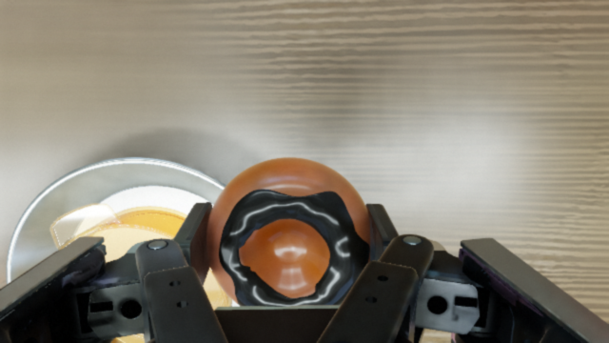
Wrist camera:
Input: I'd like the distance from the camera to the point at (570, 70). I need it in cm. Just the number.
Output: 22.4
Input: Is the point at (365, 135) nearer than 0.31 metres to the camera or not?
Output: Yep
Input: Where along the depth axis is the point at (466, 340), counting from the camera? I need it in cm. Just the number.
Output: 13.2
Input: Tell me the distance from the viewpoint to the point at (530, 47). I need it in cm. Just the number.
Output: 22.1
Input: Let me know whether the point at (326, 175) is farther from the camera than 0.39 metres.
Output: Nope
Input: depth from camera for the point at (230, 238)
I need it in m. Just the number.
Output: 0.161
